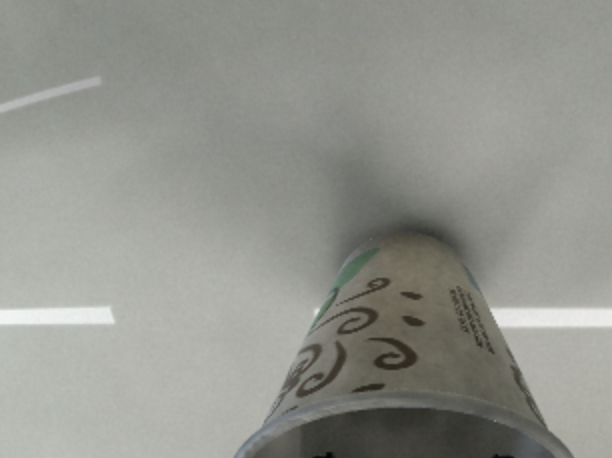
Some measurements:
> Between the surface at (143, 139) and the surface at (43, 185), how far is it?
[A] 6 centimetres [B] 18 centimetres [C] 11 centimetres [D] 31 centimetres
A
> Seen from the camera, which is farther off, the surface at (43, 185) or the surface at (435, 269)?
[A] the surface at (43, 185) [B] the surface at (435, 269)
A
> What's the camera depth reading for the surface at (143, 139)?
[A] 34 centimetres [B] 20 centimetres
B
> Where along the depth axis is the surface at (457, 405), counting from the camera?
[A] 3 centimetres [B] 8 centimetres [C] 5 centimetres [D] 13 centimetres
B
> So how far away from us is the surface at (535, 161) in this picture?
[A] 17 centimetres [B] 6 centimetres [C] 10 centimetres [D] 30 centimetres
A
> I need the actual distance from the surface at (371, 93) to the surface at (457, 405), not the on-screen one.
[A] 24 centimetres [B] 46 centimetres [C] 12 centimetres
C
> What depth would a depth sensor at the camera report for the surface at (83, 287)?
[A] 23 centimetres [B] 41 centimetres
A
> What is the depth value of the surface at (371, 93)?
[A] 40 centimetres [B] 27 centimetres [C] 18 centimetres
C
